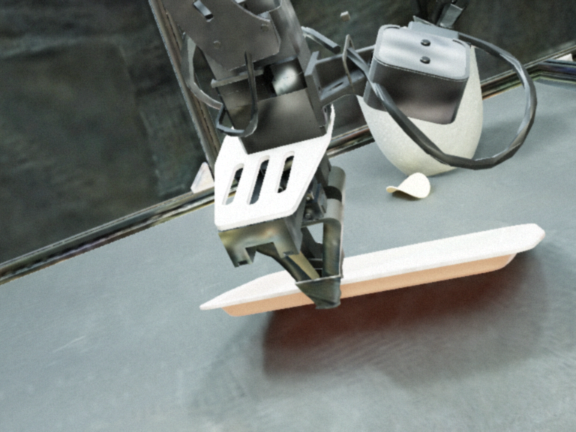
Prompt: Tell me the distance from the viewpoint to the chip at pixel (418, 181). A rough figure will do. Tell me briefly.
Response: Depth: 32 inches.

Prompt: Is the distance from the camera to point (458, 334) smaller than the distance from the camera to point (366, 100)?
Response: No.

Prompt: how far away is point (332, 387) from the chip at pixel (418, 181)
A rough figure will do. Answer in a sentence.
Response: My estimate is 13 inches.

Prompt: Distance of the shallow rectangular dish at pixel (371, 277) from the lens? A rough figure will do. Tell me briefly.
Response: Depth: 20 inches.

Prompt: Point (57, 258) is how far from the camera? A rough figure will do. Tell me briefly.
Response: Approximately 39 inches.

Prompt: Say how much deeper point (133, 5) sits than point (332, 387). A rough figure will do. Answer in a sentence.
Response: That's about 18 inches.

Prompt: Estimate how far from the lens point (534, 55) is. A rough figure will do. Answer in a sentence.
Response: I'd say 43 inches.

